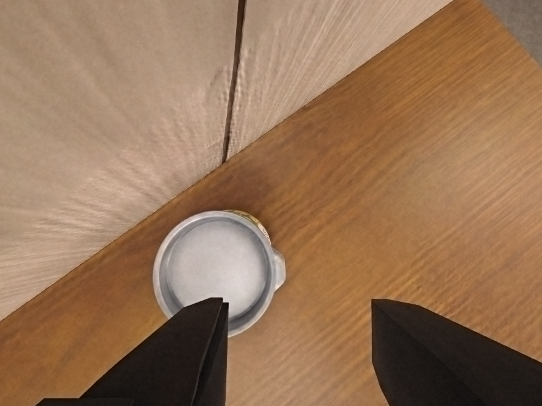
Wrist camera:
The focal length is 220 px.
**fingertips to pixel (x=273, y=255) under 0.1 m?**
yes

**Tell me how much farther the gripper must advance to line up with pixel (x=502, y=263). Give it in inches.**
4.5 in

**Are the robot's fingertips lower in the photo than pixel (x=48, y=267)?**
yes

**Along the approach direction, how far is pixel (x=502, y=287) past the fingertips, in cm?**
11.5 cm

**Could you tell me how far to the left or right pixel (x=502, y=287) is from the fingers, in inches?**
right by 7.0 in

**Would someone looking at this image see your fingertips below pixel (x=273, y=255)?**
yes

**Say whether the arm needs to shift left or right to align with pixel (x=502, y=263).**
right

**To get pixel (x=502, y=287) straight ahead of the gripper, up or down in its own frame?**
down

